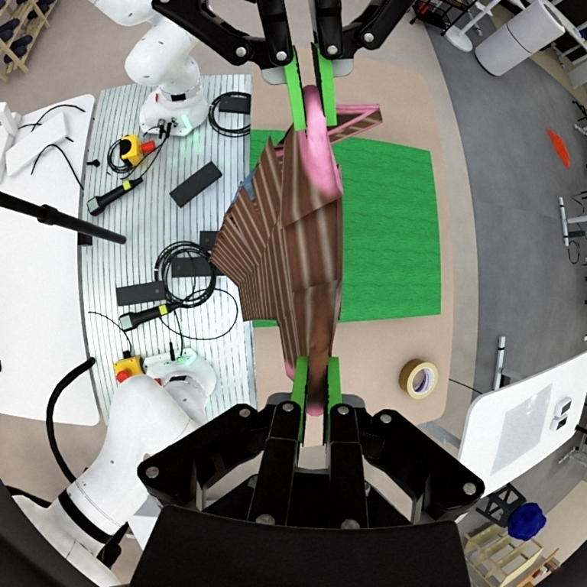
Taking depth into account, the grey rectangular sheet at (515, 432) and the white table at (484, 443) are 23.5 cm apart.
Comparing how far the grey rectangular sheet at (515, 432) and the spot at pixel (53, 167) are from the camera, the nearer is the spot at pixel (53, 167).
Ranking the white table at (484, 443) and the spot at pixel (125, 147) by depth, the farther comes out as the white table at (484, 443).
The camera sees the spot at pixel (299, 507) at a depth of 7.7 cm.
